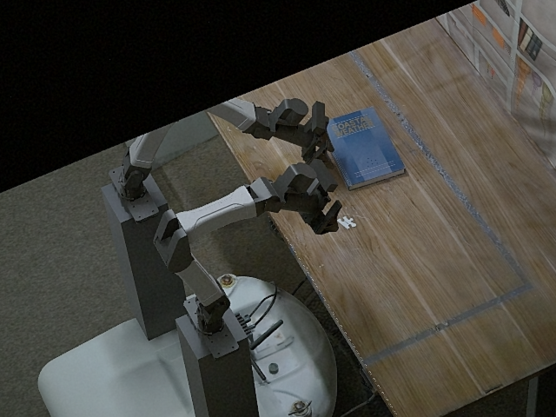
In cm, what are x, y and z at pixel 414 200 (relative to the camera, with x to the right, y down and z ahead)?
(36.7, -2.2, 439.3)

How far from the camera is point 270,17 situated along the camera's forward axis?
261.4cm

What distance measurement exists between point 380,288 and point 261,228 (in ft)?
4.252

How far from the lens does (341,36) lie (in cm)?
258.6

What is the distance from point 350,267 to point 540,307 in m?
0.502

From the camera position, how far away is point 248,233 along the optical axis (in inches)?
214.91

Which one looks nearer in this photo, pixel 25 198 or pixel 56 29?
pixel 56 29

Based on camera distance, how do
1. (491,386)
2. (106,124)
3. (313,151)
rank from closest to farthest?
(106,124)
(491,386)
(313,151)

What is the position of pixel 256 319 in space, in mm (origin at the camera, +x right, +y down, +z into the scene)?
(-64, 333, 4928)

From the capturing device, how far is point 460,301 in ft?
13.709

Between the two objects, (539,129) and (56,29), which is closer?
(56,29)

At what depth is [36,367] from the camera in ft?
17.010

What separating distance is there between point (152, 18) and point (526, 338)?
1795 millimetres

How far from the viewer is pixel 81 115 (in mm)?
2512

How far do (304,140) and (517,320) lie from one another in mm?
736

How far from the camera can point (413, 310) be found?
4.172 meters

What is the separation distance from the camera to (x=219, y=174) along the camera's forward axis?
221.50 inches

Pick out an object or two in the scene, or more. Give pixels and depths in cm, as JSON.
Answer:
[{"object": "blue book", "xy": [362, 138], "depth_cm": 451.0}]
